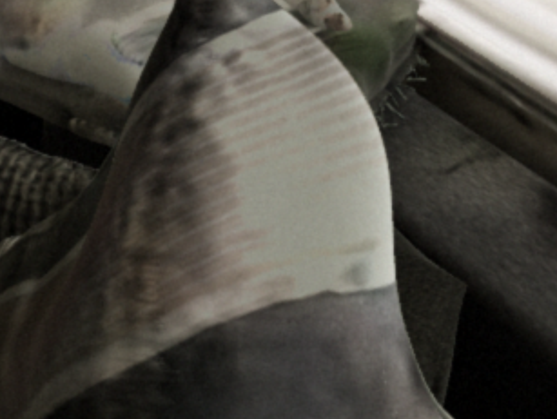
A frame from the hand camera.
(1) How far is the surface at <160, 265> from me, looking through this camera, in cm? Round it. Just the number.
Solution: 31
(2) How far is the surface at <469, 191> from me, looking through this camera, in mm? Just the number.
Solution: 638
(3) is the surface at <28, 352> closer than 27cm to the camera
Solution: Nope
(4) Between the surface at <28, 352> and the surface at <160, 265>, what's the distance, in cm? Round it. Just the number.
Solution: 10
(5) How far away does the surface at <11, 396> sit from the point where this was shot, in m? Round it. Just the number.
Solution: 0.39
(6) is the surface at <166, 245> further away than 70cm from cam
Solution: Nope
